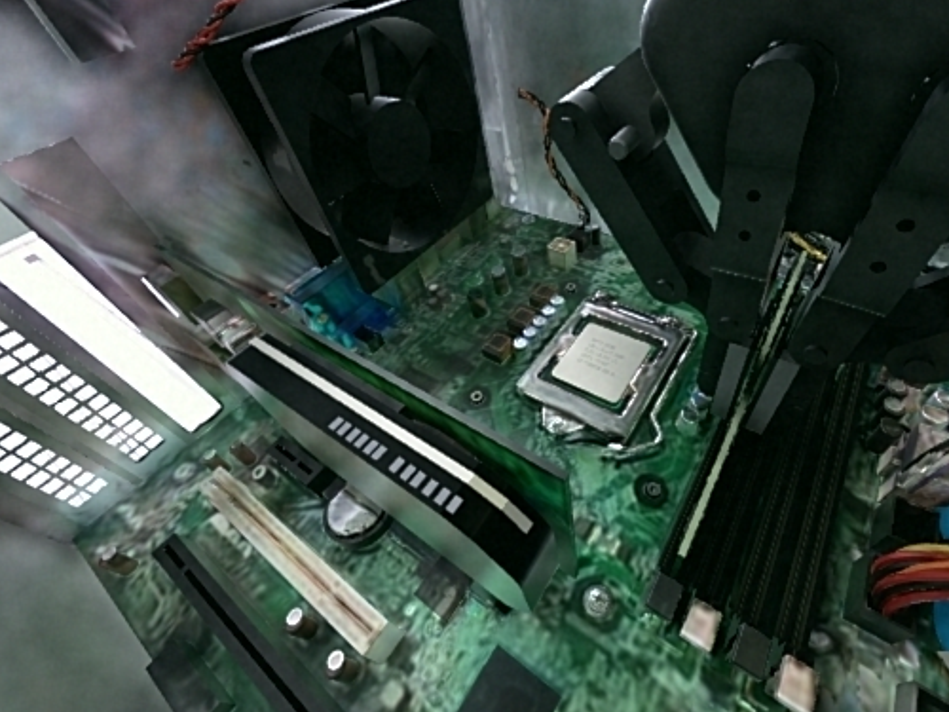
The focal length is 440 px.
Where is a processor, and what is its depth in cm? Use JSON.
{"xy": [593, 354], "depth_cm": 18.0}
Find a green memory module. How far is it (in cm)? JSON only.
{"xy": [769, 338], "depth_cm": 14.9}
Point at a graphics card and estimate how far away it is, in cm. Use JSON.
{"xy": [418, 450], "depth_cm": 8.6}
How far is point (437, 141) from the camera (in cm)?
21.2
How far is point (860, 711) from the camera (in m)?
0.105
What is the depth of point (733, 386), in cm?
13.1
